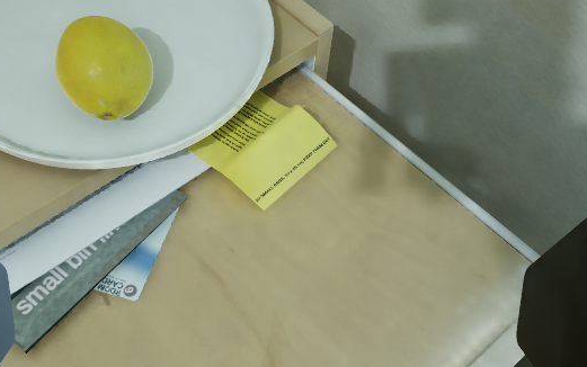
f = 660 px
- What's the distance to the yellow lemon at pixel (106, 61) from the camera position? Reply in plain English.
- Roughly 0.433 m.
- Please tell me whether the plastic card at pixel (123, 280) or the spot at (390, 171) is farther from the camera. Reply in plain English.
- The spot at (390, 171), by depth.
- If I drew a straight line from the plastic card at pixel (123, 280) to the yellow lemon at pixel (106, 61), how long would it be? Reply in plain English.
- I get 0.149 m.
